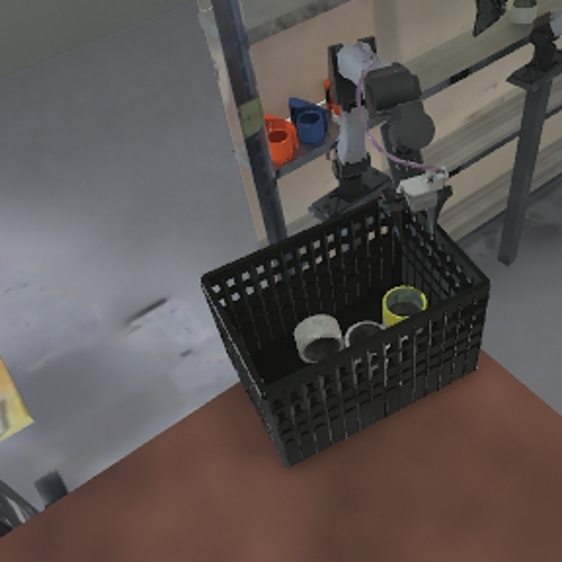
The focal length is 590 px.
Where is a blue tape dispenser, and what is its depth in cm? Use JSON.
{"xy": [303, 121], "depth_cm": 171.8}
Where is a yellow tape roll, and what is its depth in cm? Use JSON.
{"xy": [391, 299], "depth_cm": 126.2}
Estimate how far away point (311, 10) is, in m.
1.423
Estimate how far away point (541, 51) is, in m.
1.769
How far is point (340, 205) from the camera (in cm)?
150.0
